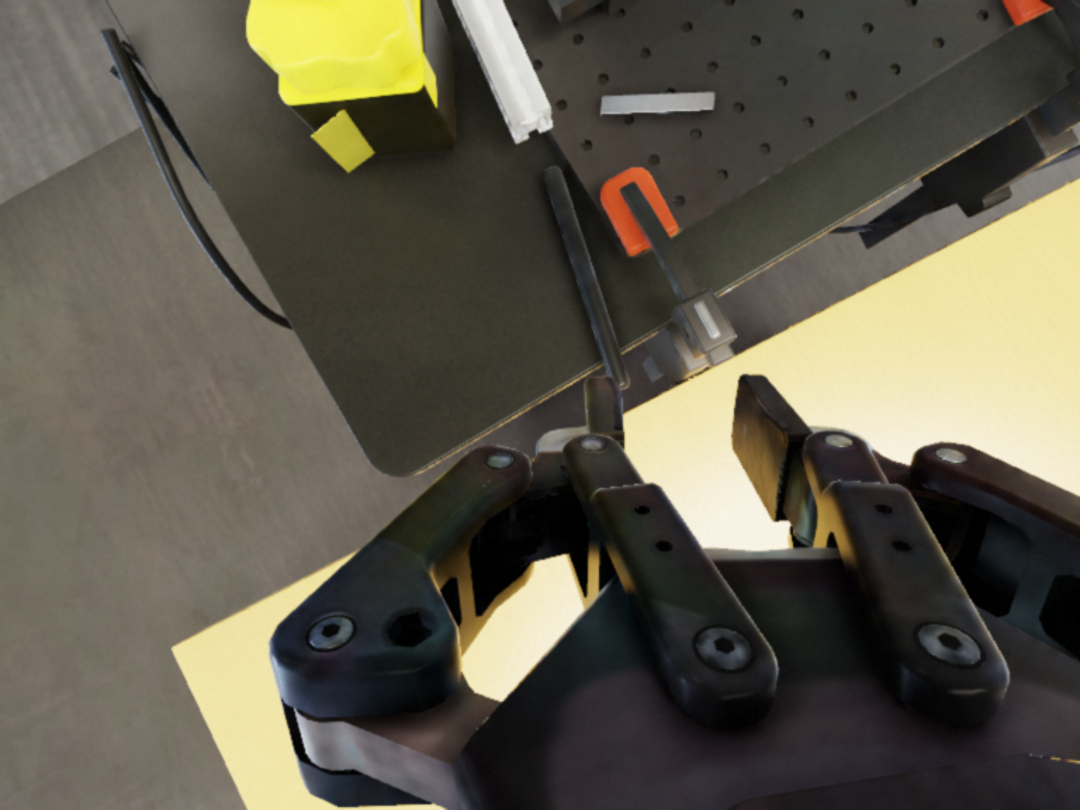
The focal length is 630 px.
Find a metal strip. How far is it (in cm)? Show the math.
Location: (698, 100)
Opposite edges: (601, 106), (714, 102)
Apparent span = sqrt((714 - 601)^2 + (106 - 102)^2) = 113 px
Physical span: about 5.7 cm
Distance = focal length * physical span / apparent span = 630 * 5.7 / 113 = 31.8 cm
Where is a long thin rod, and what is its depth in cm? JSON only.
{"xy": [591, 304], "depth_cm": 32.6}
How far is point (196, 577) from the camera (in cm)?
139.9
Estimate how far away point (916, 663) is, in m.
0.068
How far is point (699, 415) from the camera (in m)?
0.367
